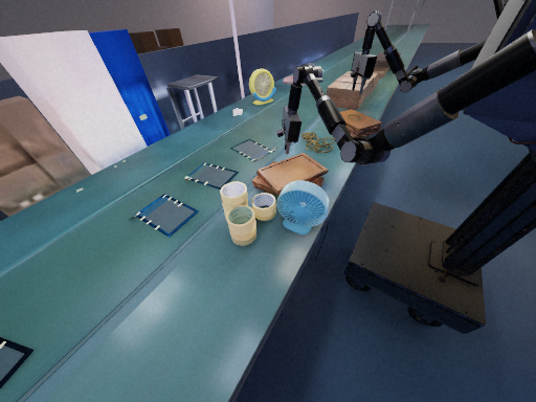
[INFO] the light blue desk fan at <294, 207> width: 16.5 centimetres
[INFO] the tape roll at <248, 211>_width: 8.1 centimetres
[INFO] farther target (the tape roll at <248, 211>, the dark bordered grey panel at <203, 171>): the dark bordered grey panel
